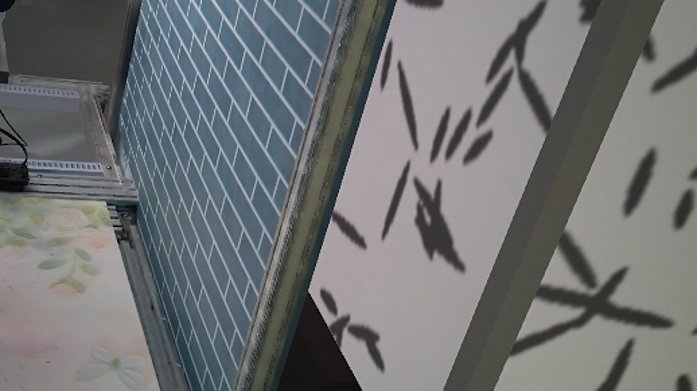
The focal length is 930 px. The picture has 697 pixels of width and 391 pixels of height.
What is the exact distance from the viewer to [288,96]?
1.153 m

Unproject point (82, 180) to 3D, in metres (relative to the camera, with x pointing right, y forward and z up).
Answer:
(-0.529, 1.830, 0.029)

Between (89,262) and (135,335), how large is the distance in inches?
7.99

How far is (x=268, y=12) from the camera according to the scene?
4.017 ft

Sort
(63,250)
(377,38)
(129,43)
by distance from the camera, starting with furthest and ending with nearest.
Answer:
(129,43), (63,250), (377,38)

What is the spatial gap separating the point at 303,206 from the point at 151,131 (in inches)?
31.41

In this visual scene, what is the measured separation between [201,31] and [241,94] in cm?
24.1

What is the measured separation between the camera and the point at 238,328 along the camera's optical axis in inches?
49.91

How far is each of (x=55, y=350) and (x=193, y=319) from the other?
21.1 cm

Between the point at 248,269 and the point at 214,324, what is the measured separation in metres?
0.153

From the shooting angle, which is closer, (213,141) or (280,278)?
(280,278)

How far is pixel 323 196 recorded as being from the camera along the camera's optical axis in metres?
1.040

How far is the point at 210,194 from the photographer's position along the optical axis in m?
1.402

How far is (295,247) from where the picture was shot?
1062mm

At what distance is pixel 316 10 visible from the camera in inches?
42.87

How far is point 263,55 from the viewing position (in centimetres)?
123.5

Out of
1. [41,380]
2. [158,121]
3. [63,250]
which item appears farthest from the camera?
[158,121]

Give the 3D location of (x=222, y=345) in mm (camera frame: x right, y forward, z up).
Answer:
(-178, 1321, -213)

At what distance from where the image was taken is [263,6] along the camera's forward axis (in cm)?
124.3

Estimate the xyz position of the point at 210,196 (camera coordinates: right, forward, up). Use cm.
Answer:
(-20.8, 140.1, -0.2)

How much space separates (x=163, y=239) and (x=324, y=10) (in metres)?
0.699

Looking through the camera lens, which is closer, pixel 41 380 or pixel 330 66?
pixel 330 66
